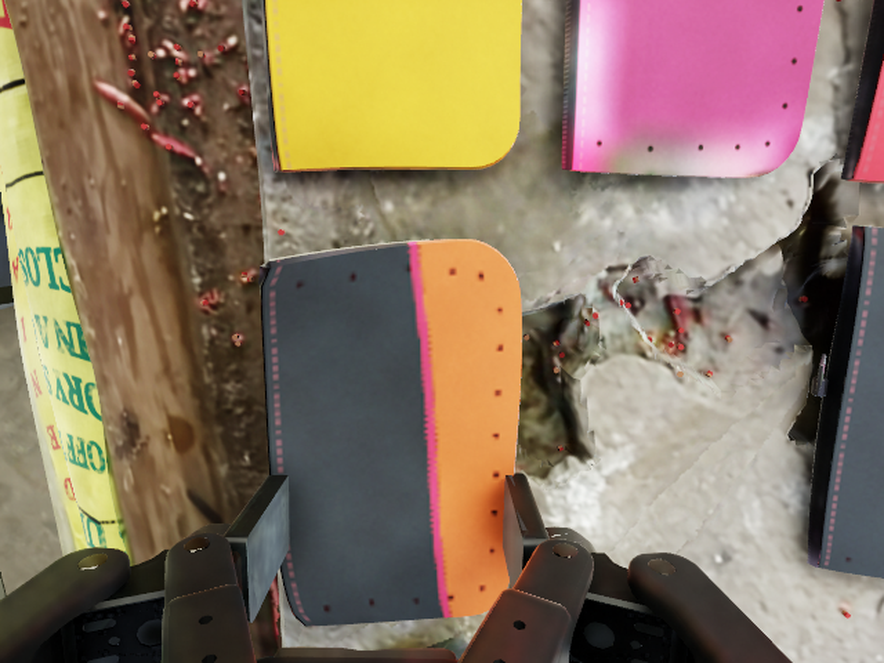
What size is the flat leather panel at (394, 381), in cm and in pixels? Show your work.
Actual size ≈ 11.1 cm
Edges: (387, 243), (407, 620)
Size in pixels = √((407 - 387)² + (620 - 243)²) = 378 px
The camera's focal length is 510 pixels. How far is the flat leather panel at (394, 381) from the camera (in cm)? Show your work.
Distance from the camera = focal length · actual size / size in pixels = 510 · 11.1 / 378 = 15.0 cm
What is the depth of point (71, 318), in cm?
20.4
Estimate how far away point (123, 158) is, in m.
0.18
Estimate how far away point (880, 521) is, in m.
0.17
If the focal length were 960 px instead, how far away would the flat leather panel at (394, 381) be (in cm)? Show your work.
Distance from the camera = focal length · actual size / size in pixels = 960 · 11.1 / 378 = 28.2 cm
